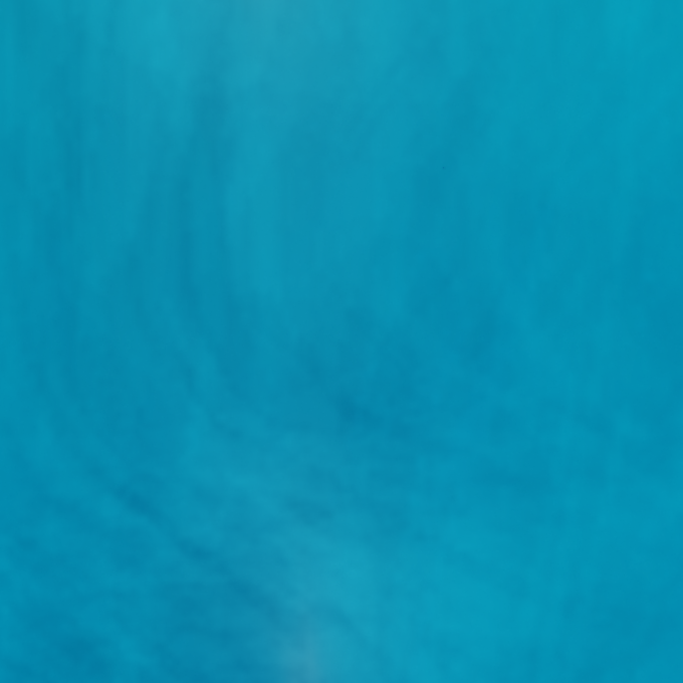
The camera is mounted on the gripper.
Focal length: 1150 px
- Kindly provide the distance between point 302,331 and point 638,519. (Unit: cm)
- Approximately 3.3 cm
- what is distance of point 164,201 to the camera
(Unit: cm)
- Approximately 8.3 cm
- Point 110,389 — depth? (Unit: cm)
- Approximately 8.8 cm
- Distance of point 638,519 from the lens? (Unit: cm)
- Approximately 9.7 cm
